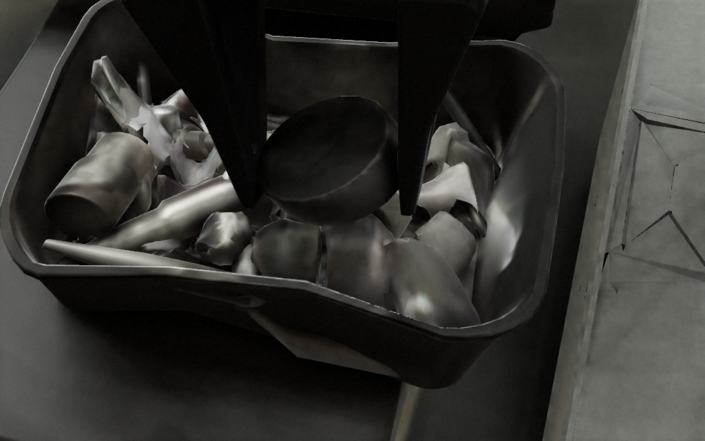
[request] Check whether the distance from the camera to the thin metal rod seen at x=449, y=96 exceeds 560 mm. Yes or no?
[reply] no
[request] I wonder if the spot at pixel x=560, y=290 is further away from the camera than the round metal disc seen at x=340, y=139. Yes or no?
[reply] yes
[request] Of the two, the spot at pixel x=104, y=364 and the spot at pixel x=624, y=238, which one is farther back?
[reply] The spot at pixel x=624, y=238 is the farther one.
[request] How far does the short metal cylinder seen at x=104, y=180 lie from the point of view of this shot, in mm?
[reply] The short metal cylinder seen at x=104, y=180 sits about 370 mm away.
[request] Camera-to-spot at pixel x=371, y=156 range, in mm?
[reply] It's 324 mm away.
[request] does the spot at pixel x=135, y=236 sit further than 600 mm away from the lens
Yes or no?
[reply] no
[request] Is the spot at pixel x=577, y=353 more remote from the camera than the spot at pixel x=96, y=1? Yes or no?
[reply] yes
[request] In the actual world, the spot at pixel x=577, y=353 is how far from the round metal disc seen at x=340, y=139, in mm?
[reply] I get 408 mm.
